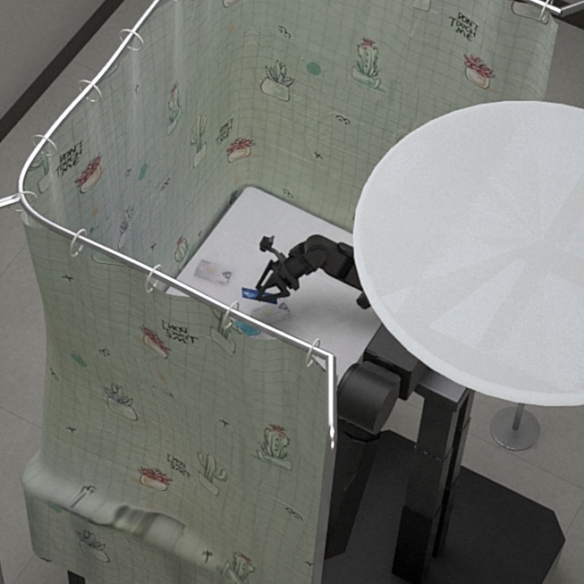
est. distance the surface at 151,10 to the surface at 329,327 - 1.10m.
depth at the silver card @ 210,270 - 4.69m.
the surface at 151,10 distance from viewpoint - 3.81m.
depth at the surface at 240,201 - 4.82m.
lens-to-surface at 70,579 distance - 4.79m.
